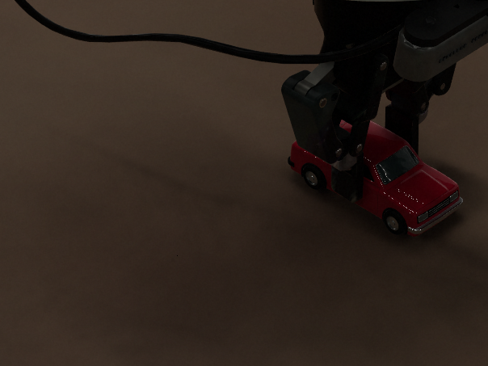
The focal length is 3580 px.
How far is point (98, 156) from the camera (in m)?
2.244
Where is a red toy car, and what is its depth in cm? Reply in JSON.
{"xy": [395, 195], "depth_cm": 217.0}
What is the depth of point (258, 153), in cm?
224.5
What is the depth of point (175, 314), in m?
2.130
